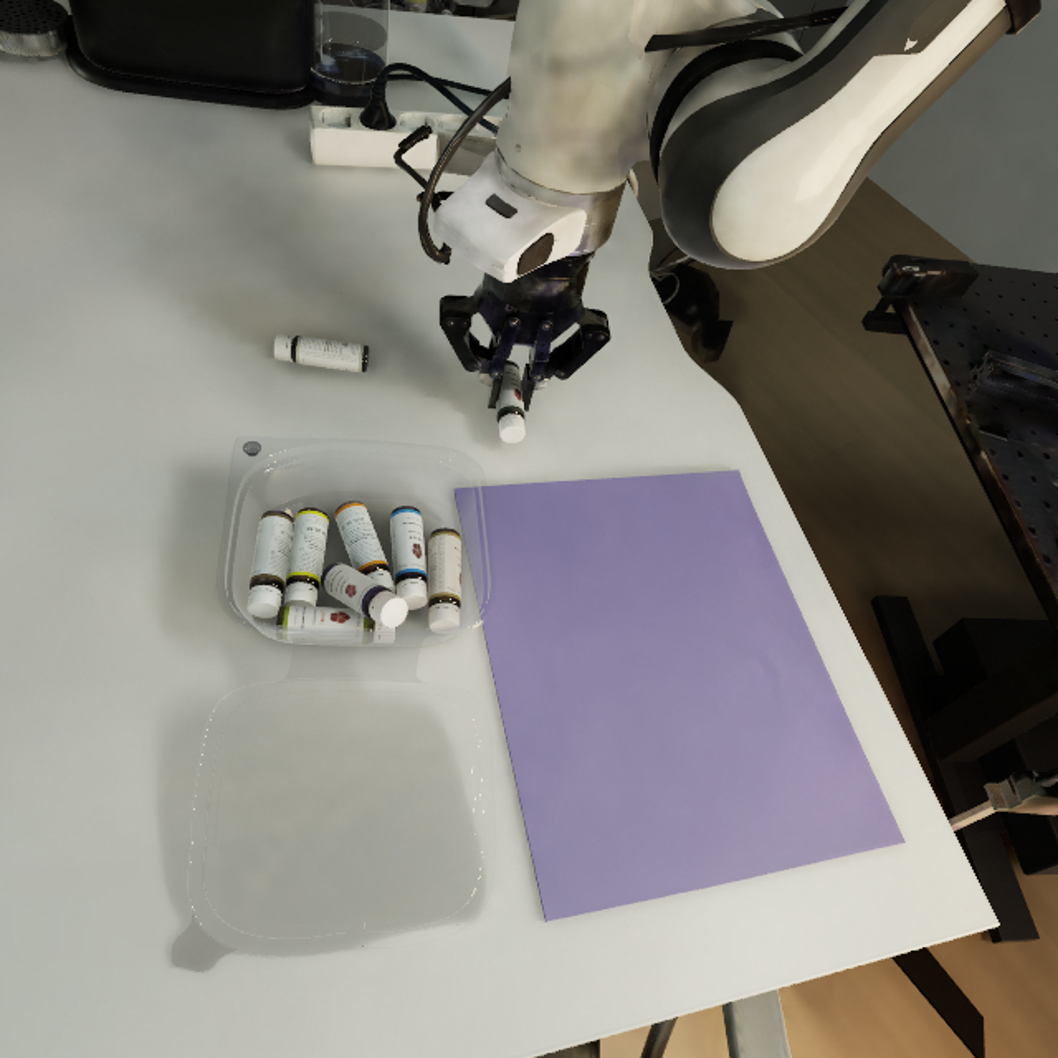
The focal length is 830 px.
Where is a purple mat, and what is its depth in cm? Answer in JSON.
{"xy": [695, 713], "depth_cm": 59.2}
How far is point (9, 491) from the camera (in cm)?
59.5
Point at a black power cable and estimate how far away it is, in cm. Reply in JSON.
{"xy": [407, 68], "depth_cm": 81.8}
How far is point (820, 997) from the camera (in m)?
1.203
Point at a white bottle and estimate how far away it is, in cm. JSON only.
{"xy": [273, 574], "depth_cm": 56.6}
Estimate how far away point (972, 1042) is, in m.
1.200
